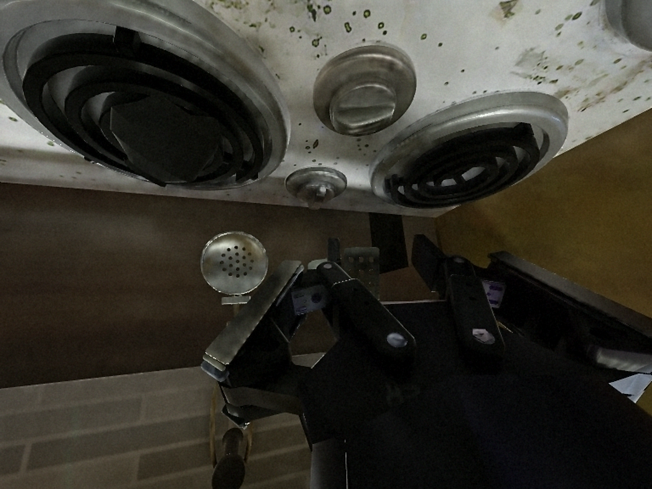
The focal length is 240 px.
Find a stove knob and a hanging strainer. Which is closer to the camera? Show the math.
Stove knob: pixel (373, 98), depth ~ 12.0 cm
Hanging strainer: pixel (206, 262), depth ~ 16.7 cm
Compare the depths: 12.0 < 16.7
Answer: stove knob
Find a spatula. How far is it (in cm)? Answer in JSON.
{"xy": [368, 251], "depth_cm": 19.3}
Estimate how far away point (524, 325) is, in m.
0.105
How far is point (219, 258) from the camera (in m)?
0.171
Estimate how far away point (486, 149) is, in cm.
15.7
